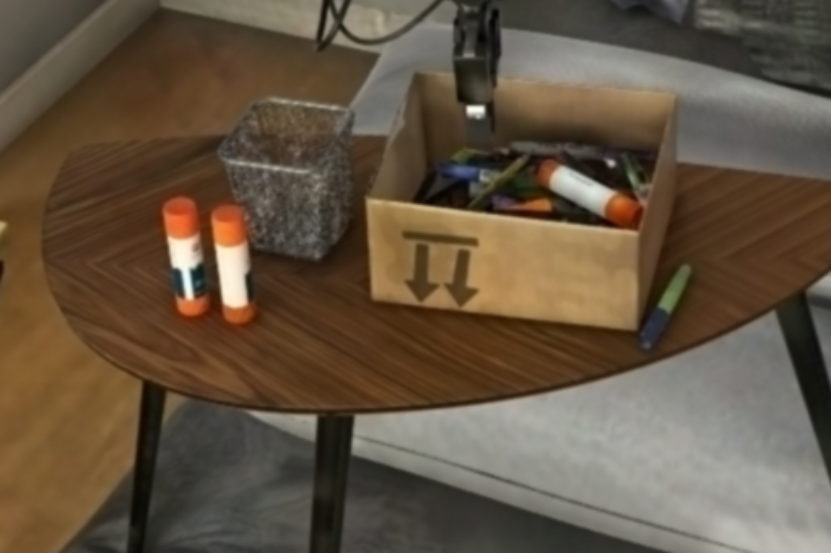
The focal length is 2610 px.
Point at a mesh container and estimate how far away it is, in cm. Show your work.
Location: (319, 236)
Endpoints: (283, 255), (288, 97)
Size in the image = √((288 − 283)² + (255 − 97)²) = 158 px
True size ≈ 13.7 cm
Distance from the camera = focal length × true size / size in the image = 2610 × 13.7 / 158 = 226.3 cm
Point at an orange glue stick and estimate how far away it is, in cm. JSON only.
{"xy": [189, 278], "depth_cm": 219.1}
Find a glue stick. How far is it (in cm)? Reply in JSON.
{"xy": [604, 202], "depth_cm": 219.2}
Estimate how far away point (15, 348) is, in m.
3.78
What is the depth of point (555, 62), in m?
2.89
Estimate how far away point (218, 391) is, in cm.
212.6
